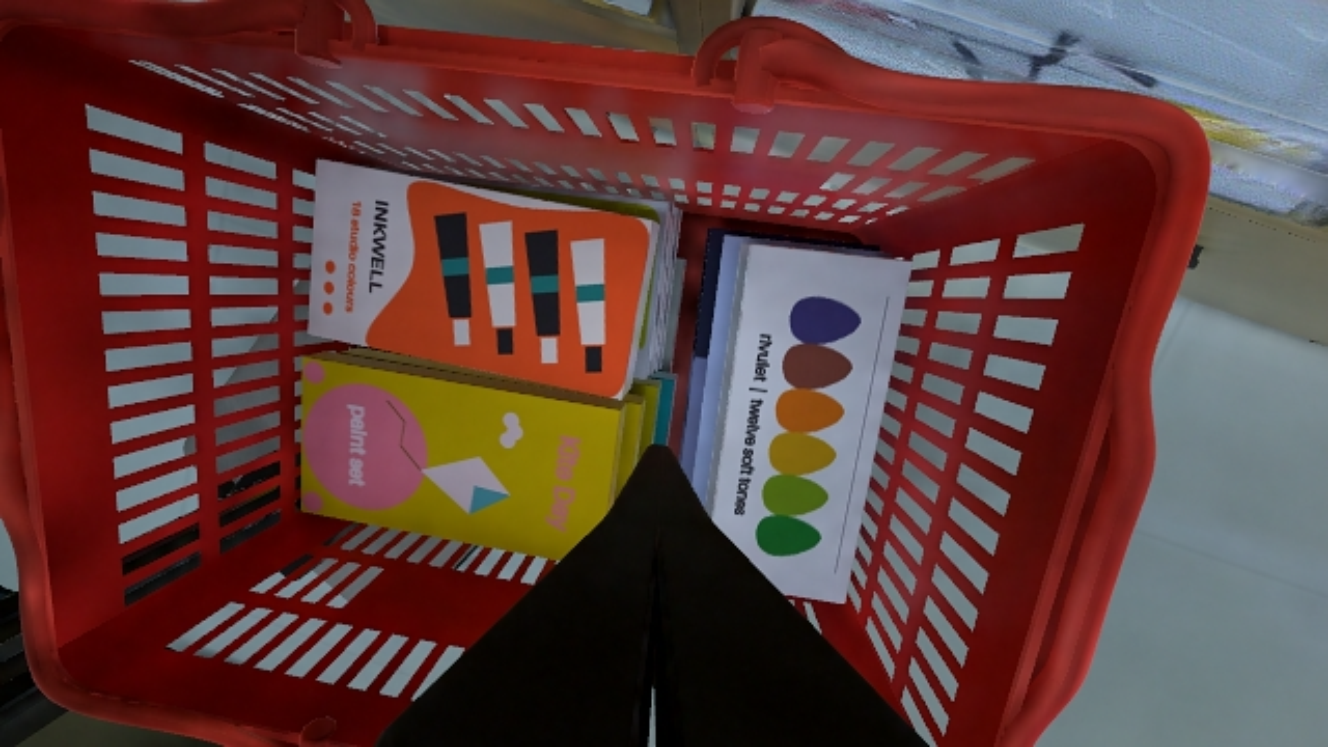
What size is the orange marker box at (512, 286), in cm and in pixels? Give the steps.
True size ~ 21.7 cm
Endpoints: (311, 249), (644, 311)
Size in the image = sqrt((644 - 311)**2 + (311 - 249)**2) = 339 px
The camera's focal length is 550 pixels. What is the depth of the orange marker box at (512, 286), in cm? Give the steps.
Distance = focal length * true size / size in the image = 550 * 21.7 / 339 = 35.2 cm
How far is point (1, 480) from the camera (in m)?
0.241
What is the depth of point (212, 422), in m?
0.315
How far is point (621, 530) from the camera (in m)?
0.074
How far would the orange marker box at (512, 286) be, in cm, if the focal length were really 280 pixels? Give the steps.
Distance = focal length * true size / size in the image = 280 * 21.7 / 339 = 17.9 cm
